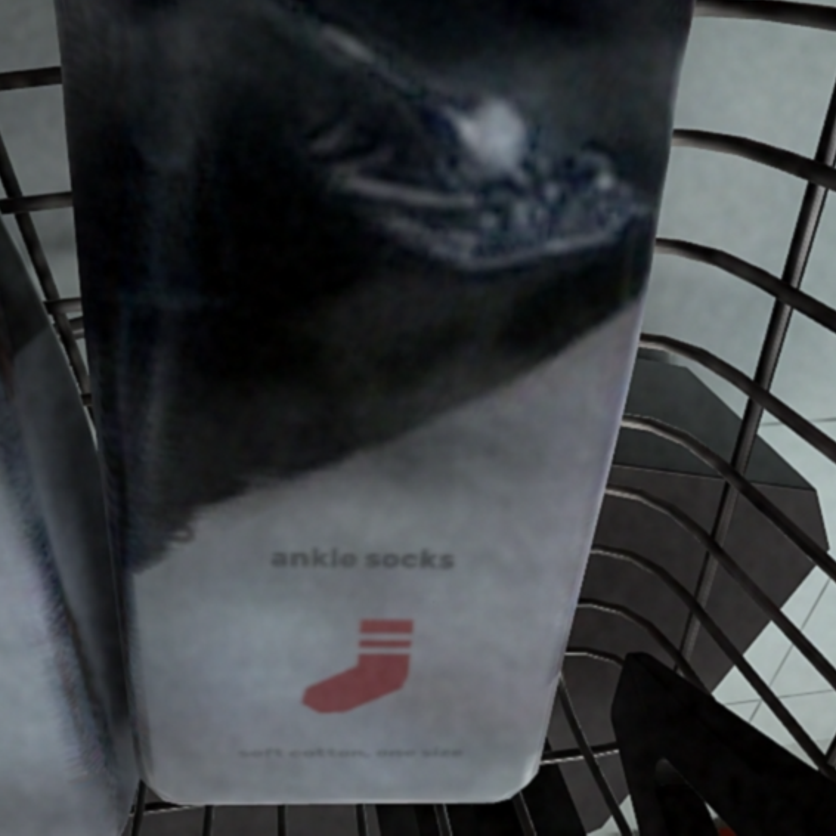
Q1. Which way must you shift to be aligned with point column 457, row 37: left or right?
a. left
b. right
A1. b

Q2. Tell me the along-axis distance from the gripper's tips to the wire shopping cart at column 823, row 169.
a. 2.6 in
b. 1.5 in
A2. b

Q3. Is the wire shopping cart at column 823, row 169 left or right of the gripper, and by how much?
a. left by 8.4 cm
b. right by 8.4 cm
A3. b

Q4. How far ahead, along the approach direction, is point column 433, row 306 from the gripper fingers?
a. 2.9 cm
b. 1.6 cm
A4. a

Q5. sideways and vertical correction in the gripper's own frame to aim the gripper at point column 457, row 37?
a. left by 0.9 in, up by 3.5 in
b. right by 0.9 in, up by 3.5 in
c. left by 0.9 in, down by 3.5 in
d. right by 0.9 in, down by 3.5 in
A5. b

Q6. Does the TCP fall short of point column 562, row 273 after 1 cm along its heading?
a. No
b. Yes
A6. b

